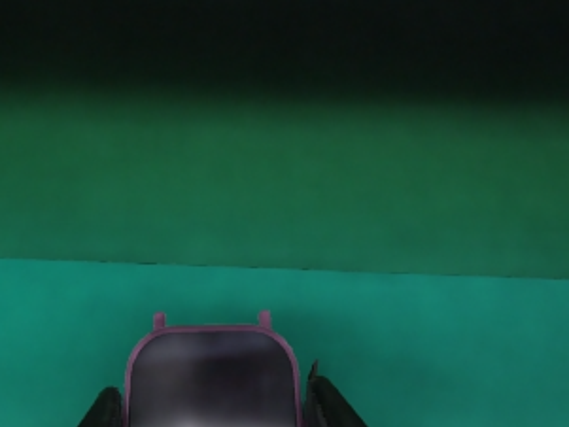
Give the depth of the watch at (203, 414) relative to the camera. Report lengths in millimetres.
around 87 millimetres
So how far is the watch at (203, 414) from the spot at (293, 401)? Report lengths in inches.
around 0.7 inches
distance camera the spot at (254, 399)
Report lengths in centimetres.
around 9.0 centimetres
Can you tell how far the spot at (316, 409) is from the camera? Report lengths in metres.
around 0.088 metres
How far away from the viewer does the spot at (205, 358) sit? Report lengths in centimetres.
around 9.1 centimetres
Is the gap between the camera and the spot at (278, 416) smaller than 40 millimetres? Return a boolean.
false
